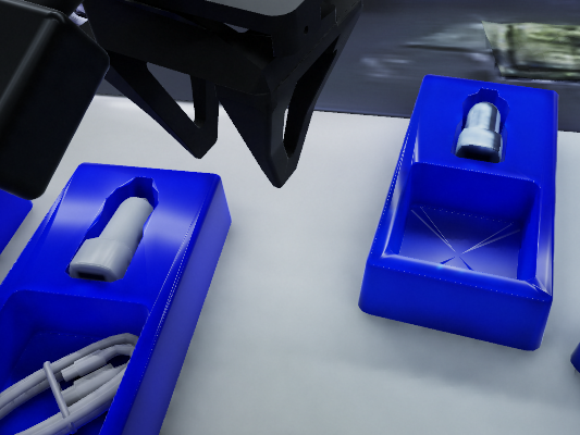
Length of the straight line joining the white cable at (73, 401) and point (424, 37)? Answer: 36.1 centimetres
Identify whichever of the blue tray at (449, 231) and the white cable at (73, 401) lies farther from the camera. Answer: The blue tray
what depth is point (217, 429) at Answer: 25.0 centimetres
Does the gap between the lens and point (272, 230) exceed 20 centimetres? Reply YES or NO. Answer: YES
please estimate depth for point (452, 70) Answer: 43.8 centimetres
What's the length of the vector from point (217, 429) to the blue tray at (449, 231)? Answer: 15.3 centimetres
